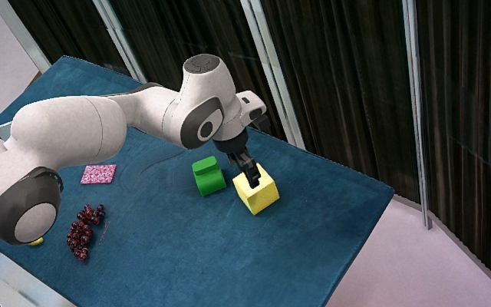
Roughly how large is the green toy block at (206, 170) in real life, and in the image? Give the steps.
True size ≈ 8.1 cm
Edges: (202, 159), (214, 190)
Apparent size = √((214 − 202)² + (190 − 159)²) = 33 px
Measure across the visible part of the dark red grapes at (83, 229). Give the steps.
True size ≈ 5.5 cm
Edges: (71, 224), (92, 233)
Apparent size = √((92 − 71)² + (233 − 224)²) = 23 px
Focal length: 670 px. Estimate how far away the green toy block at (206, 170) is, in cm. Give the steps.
Depth = focal length × true size / apparent size = 670 × 8.1 / 33 = 164.5 cm
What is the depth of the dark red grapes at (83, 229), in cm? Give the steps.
Depth = focal length × true size / apparent size = 670 × 5.5 / 23 = 160.2 cm
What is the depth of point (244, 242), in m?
1.522
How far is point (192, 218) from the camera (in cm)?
160.0
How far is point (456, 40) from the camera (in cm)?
144.7
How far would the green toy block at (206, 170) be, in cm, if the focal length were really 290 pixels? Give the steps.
Depth = focal length × true size / apparent size = 290 × 8.1 / 33 = 71.2 cm
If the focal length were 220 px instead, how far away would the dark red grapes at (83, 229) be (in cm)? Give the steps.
Depth = focal length × true size / apparent size = 220 × 5.5 / 23 = 52.6 cm
